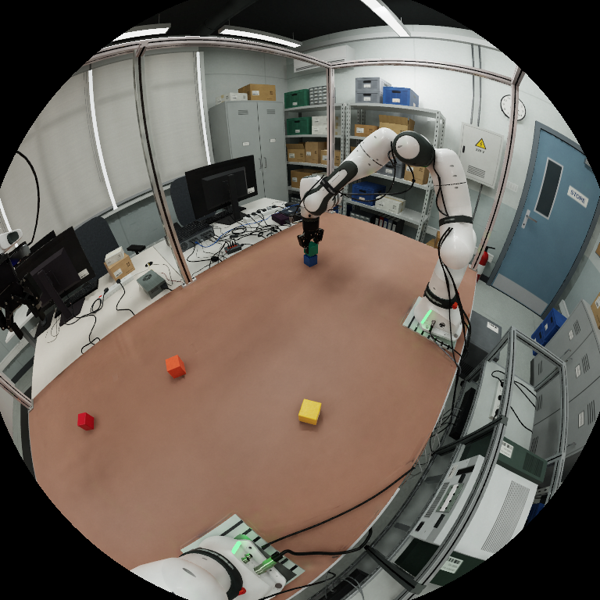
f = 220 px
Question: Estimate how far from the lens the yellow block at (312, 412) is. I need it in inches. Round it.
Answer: 20 in

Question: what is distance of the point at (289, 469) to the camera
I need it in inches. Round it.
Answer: 17 in

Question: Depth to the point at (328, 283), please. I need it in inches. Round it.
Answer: 38 in

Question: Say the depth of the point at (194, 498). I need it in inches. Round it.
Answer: 14 in

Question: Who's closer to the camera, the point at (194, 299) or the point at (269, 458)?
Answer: The point at (269, 458)

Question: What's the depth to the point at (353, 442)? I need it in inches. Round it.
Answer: 19 in

